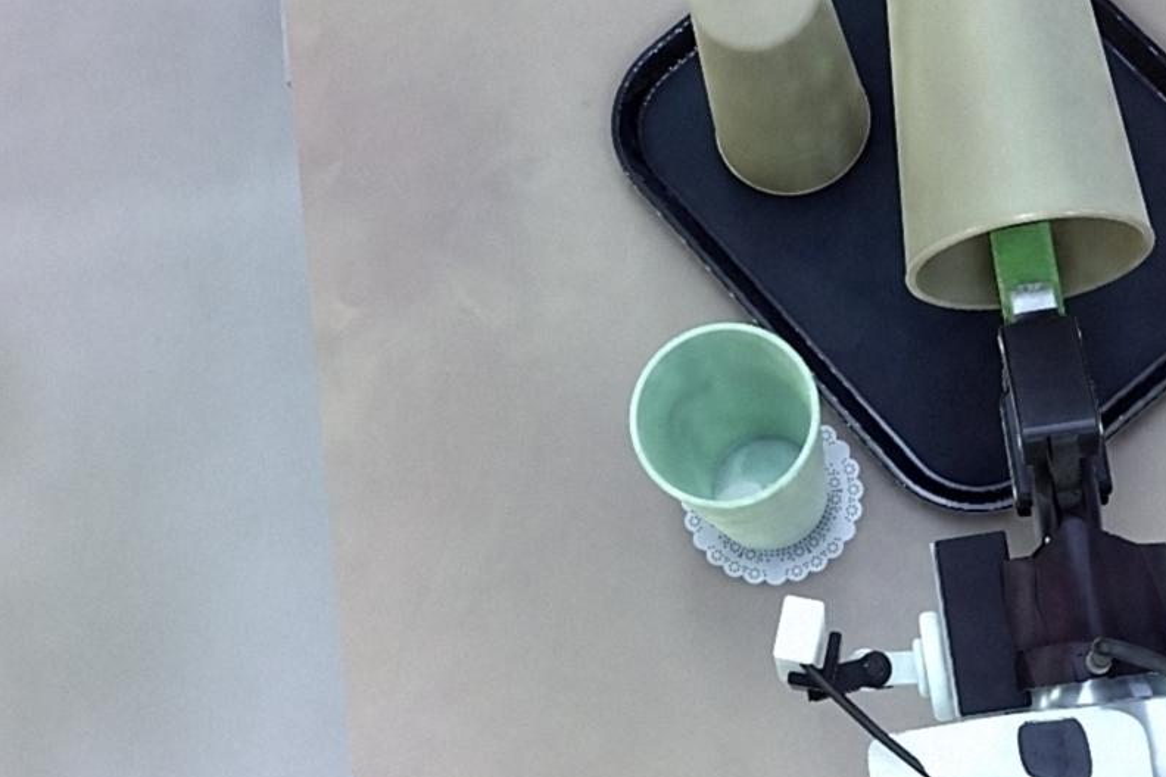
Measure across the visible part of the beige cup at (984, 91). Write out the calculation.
Physical span ≈ 7.7 cm
Endpoints: (893, 98), (1111, 83)
Span in pixels = √((1111 - 893)² + (98 - 83)²) = 219 px
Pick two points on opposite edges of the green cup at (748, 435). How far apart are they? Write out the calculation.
Physical span ≈ 8.6 cm
Endpoints: (634, 449), (821, 427)
Span in pixels = √((821 - 634)² + (449 - 427)²) = 188 px
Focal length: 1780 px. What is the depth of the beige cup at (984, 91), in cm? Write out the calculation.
Distance = focal length · physical span / span in pixels = 1780 · 7.7 / 219 = 62.6 cm
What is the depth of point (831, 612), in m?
0.951
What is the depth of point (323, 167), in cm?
106.2
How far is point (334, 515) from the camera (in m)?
1.009
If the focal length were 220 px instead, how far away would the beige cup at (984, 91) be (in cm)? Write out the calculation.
Distance = focal length · physical span / span in pixels = 220 · 7.7 / 219 = 7.7 cm
